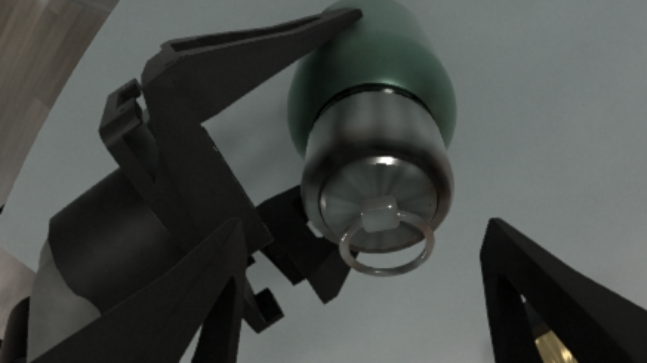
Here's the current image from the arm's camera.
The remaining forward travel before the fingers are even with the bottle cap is 9 millimetres.
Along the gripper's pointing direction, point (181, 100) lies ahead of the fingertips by 27 millimetres.
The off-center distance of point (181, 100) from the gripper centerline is 52 millimetres to the left.
